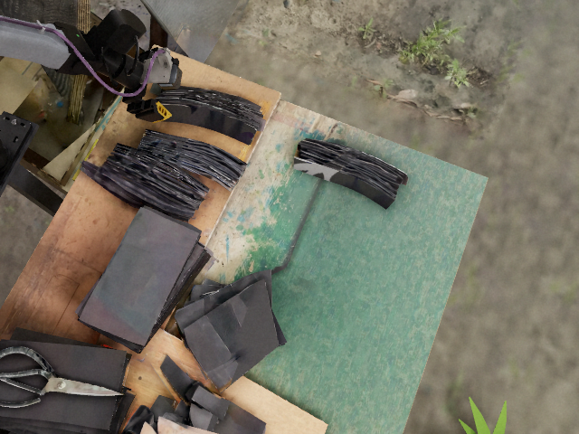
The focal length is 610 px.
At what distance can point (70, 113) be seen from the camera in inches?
72.83

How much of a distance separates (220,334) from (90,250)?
322 millimetres

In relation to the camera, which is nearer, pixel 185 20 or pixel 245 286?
pixel 245 286

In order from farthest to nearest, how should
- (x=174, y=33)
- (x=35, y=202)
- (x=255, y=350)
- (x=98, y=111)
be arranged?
(x=98, y=111) > (x=174, y=33) > (x=35, y=202) > (x=255, y=350)

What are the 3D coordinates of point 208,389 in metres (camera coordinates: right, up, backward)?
(-0.150, -0.319, -1.119)

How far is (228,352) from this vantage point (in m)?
1.128

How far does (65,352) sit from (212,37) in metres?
1.265

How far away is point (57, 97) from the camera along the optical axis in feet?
6.796

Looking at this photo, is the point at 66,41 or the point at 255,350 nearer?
the point at 66,41

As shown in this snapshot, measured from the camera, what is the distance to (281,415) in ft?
3.703

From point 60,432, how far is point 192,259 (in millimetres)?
377

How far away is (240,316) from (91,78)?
1.571 metres

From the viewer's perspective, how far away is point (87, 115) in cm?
205.5

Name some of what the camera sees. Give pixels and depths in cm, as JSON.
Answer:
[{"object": "steel scissors", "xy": [78, 387], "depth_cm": 104.9}]

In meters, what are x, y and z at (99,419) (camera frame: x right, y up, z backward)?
(-0.326, -0.349, -1.042)

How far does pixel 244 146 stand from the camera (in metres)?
1.280

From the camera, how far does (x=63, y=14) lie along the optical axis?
4.969 ft

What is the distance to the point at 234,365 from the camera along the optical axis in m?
1.120
